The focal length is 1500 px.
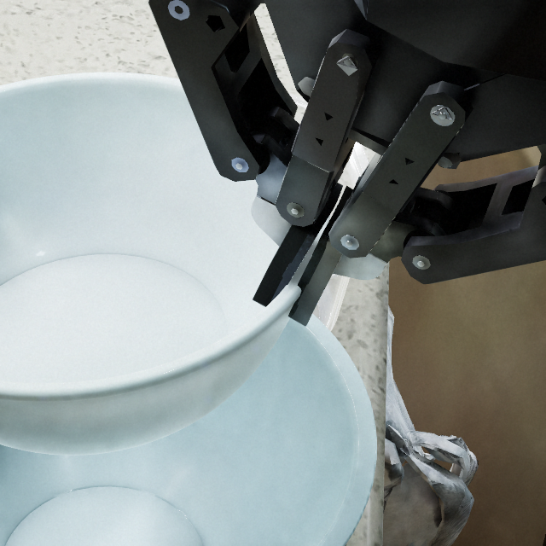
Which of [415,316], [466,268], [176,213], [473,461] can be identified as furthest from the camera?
[415,316]

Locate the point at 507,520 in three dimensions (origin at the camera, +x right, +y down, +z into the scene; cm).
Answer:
(19.4, 20.5, 124.7)

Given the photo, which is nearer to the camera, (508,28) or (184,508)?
(508,28)

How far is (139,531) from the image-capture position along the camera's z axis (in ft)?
1.866

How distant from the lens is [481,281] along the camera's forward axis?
1069mm

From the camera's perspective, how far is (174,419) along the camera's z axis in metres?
0.424

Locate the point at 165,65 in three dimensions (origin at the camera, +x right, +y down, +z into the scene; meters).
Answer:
(-0.057, -0.110, 0.800)

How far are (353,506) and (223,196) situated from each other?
110 millimetres

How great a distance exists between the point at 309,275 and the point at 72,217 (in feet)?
0.425

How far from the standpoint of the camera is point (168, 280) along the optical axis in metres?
0.505

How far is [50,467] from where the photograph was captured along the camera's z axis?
581 millimetres

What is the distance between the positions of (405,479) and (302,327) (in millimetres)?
240

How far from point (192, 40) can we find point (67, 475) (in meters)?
0.259

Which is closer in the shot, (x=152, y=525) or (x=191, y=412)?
(x=191, y=412)

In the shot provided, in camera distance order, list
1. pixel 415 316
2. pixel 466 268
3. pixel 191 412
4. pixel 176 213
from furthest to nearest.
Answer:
1. pixel 415 316
2. pixel 176 213
3. pixel 191 412
4. pixel 466 268

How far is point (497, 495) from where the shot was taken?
1.225 m

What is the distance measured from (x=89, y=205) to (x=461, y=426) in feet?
2.312

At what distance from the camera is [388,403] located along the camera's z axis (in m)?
0.719

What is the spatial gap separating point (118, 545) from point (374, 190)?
0.239 meters

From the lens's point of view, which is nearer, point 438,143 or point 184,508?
point 438,143

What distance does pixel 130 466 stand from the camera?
0.586 m

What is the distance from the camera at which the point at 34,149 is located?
508mm

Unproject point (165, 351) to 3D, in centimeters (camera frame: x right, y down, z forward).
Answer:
(-3.4, 2.5, 47.9)
